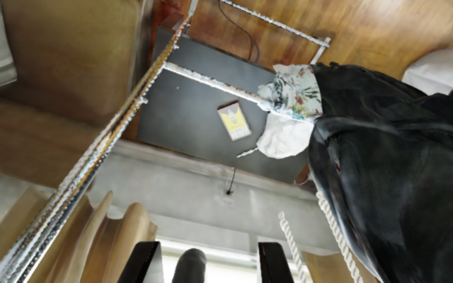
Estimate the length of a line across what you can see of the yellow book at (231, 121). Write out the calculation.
Actual size ≈ 10.7 cm
Edge pixels: (224, 125), (244, 116)
Size in the image = sqrt((244 - 224)^2 + (125 - 116)^2) = 22 px
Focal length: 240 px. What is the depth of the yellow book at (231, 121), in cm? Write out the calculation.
Depth = focal length * actual size / size in the image = 240 * 10.7 / 22 = 116.7 cm
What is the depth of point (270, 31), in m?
1.35
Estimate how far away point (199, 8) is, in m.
1.28
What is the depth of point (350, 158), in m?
0.59
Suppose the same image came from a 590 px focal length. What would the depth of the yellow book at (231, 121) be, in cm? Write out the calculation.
Depth = focal length * actual size / size in the image = 590 * 10.7 / 22 = 287.0 cm
